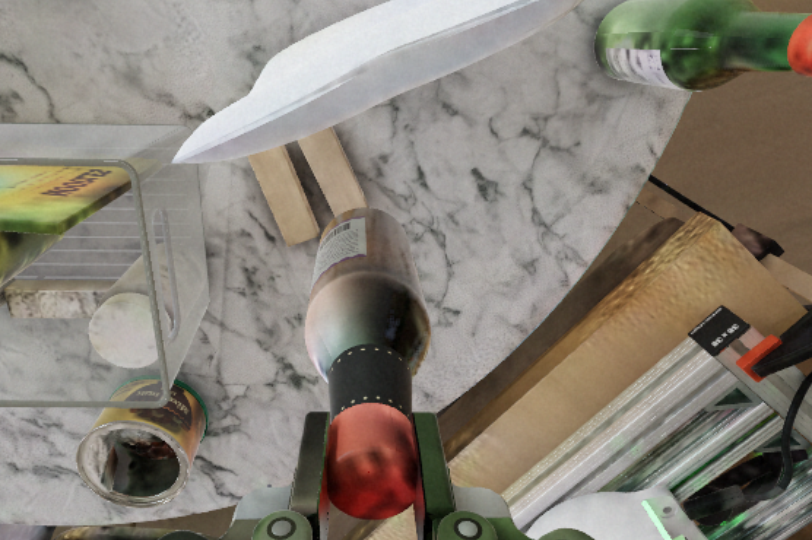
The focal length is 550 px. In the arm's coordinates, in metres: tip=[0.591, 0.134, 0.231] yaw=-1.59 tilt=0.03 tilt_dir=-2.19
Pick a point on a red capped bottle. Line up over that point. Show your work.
Red capped bottle: at (367, 342)
Going straight down, the gripper lands at: (360, 247)
Gap right in the picture: about 0.000 m
Gap up in the picture: about 0.015 m (measured in the arm's xy plane; from this camera angle, the point appears below the landing spot)
Picture right, in the arm's axes = (cos(yaw), sin(yaw)) = (cos(-1.59), sin(-1.59)) = (-0.019, -1.000)
Picture up, in the arm's axes = (-sin(yaw), cos(yaw)) = (1.000, -0.019)
Move = gap right * picture right + gap up * picture up = 0.000 * (-0.019, -1.000) + 0.015 * (1.000, -0.019) = (0.015, 0.000) m
Target = tip + move = (0.591, 0.134) + (0.015, 0.000) = (0.606, 0.134) m
Distance to move = sqrt(0.015^2 + 0.000^2) = 0.015 m
Lined up already (within 0.02 m)? 0.015 < 0.02, so yes
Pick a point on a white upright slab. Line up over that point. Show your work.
White upright slab: at (387, 47)
Going straight down, the gripper lands at: (360, 247)
Gap right in the picture: about 0.006 m
Gap up in the picture: about 0.103 m
Picture right, in the arm's axes = (cos(yaw), sin(yaw)) = (cos(-1.59), sin(-1.59)) = (-0.019, -1.000)
Picture up, in the arm's axes = (-sin(yaw), cos(yaw)) = (1.000, -0.019)
Move = gap right * picture right + gap up * picture up = 0.006 * (-0.019, -1.000) + 0.103 * (1.000, -0.019) = (0.103, -0.008) m
Target = tip + move = (0.591, 0.134) + (0.103, -0.008) = (0.694, 0.126) m
Distance to move = sqrt(0.103^2 + (-0.008)^2) = 0.103 m
Lined up already (within 0.02 m)? 0.103 >= 0.02, so no
